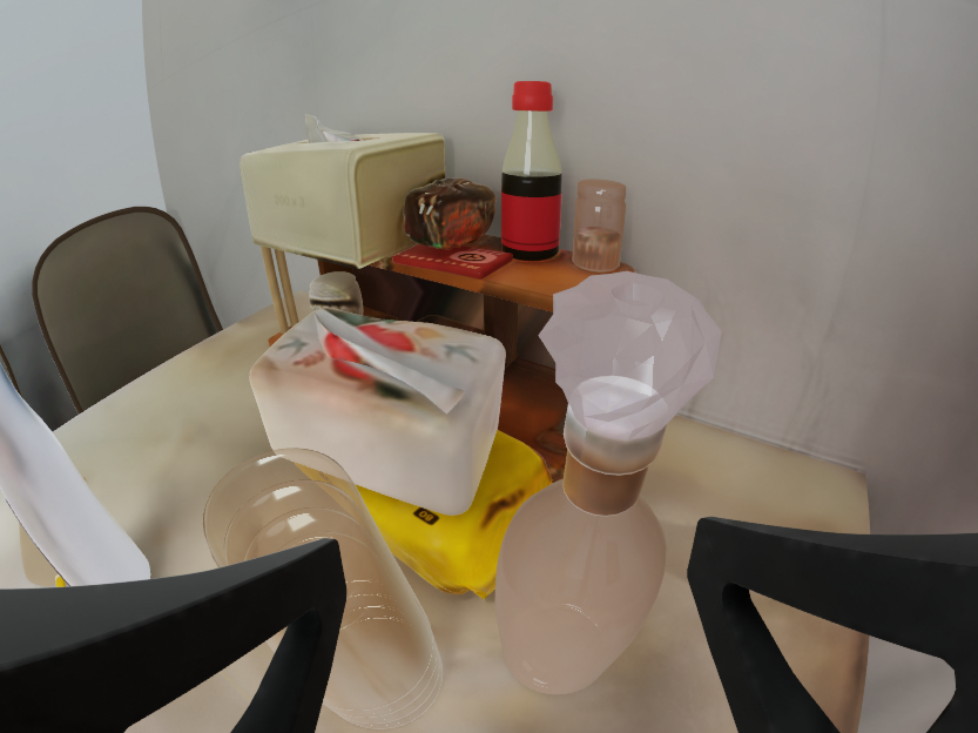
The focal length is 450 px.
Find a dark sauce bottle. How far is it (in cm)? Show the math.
Location: (519, 215)
Endpoints: (501, 186), (562, 186)
Span in the image = 562 - 501 = 61 px
Physical span ≈ 5.0 cm
Distance = focal length * physical span / span in the image = 450 * 5.0 / 61 = 36.9 cm
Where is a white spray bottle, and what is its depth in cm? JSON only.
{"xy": [65, 495], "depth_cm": 17.3}
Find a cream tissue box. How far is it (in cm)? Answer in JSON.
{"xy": [307, 199], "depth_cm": 37.0}
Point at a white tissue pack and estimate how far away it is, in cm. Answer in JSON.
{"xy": [365, 376], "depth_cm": 24.0}
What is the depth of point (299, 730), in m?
0.046
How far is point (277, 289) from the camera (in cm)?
51.3
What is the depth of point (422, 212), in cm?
35.3
